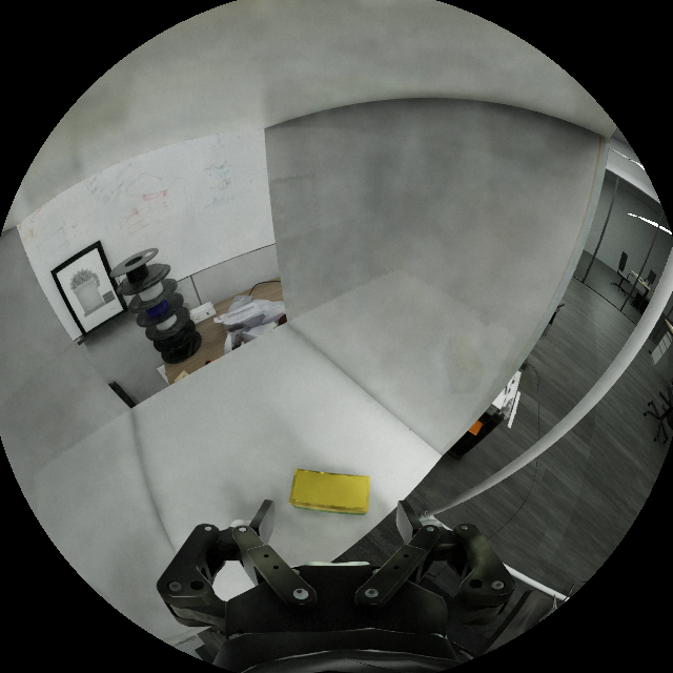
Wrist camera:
- sensor-to-crumpled white sheet at (255, 311) distance: 883mm.
- the filament spool at (159, 332) range from camera: 725mm.
- d(the filament spool at (159, 332), the yellow block at (337, 490)): 871mm.
- distance between pixel (343, 313) and pixel (532, 317): 177mm.
